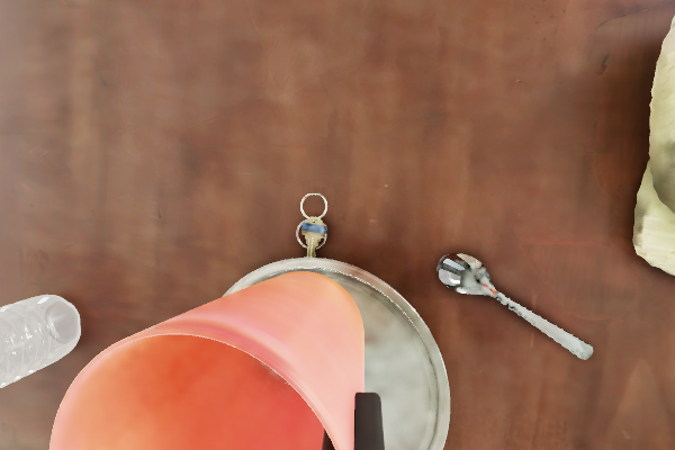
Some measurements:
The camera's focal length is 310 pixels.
How big is the gap between the gripper tips and the spoon at pixel (x=449, y=269) in cm? Answer: 15.9 centimeters
